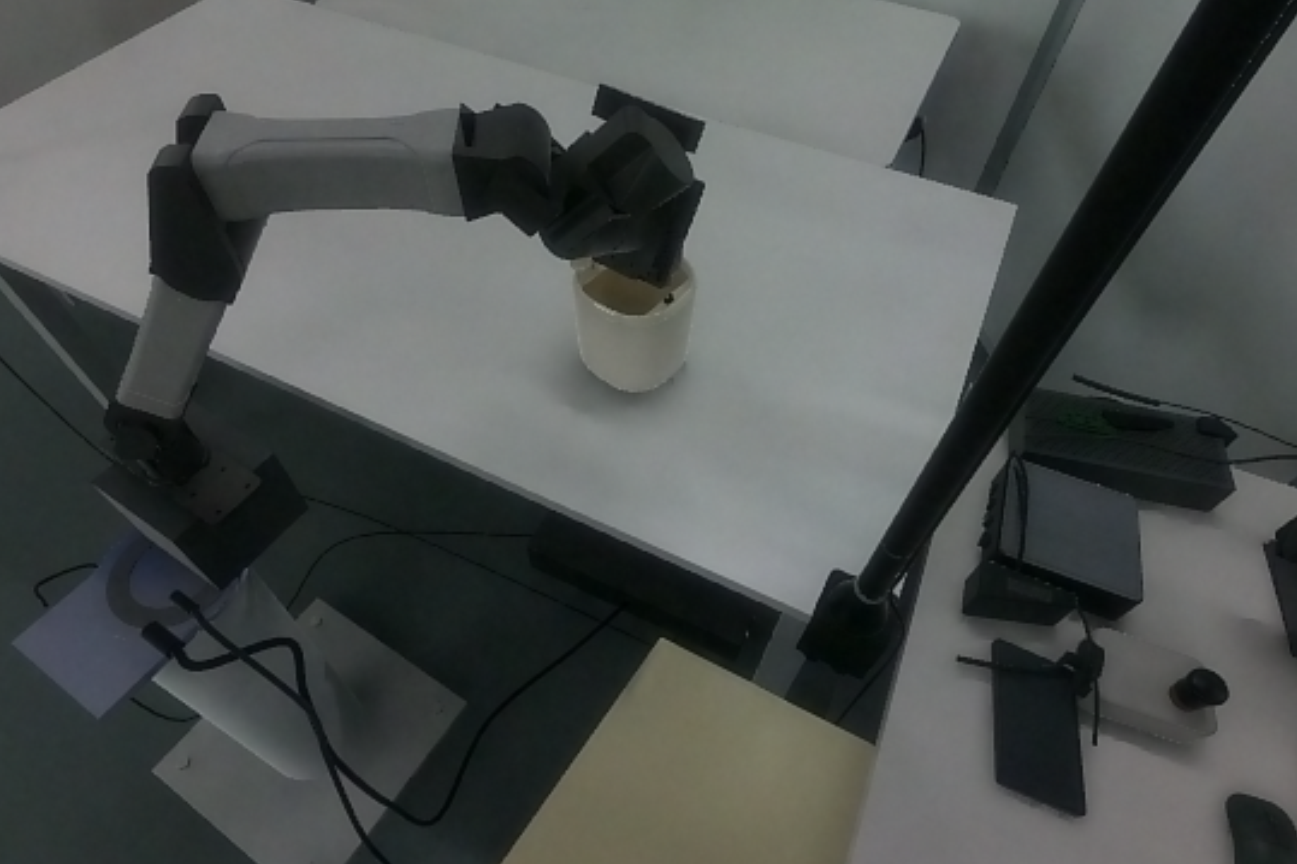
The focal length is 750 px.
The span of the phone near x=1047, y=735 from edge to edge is 0.085 m.
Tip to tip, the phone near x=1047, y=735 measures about 0.122 m.
